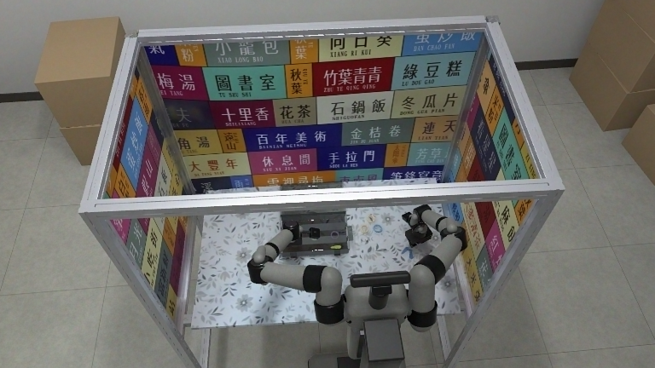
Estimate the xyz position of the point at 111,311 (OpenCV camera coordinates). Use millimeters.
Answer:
(-1207, 712, 2937)

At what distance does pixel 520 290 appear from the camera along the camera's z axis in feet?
9.855

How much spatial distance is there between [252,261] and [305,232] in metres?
0.439

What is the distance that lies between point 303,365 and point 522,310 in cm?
125.2

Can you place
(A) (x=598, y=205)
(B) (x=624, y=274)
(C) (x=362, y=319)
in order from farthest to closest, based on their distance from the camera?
(A) (x=598, y=205) → (B) (x=624, y=274) → (C) (x=362, y=319)

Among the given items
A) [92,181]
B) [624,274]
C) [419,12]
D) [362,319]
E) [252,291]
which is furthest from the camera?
[419,12]

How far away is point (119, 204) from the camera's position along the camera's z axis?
4.420 feet

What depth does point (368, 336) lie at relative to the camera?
158.3 centimetres

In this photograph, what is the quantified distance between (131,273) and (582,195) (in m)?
2.884

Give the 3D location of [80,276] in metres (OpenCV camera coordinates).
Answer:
(-1.439, 0.539, 3.065)

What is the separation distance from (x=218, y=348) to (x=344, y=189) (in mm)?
1791

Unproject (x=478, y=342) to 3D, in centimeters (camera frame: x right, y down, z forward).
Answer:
(81.4, 85.1, 282.8)

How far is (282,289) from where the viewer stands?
2.201 metres

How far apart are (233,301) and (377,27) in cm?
122.2

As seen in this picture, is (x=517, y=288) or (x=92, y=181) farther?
(x=517, y=288)

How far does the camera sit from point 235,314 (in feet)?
7.008

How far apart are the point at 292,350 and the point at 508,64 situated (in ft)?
6.126

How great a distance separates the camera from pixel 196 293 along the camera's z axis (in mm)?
2195

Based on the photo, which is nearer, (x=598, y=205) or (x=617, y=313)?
(x=617, y=313)

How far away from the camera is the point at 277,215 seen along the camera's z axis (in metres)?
2.418

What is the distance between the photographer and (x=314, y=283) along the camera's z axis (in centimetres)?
161.9

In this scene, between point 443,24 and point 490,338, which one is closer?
point 443,24

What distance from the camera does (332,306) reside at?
5.343 feet
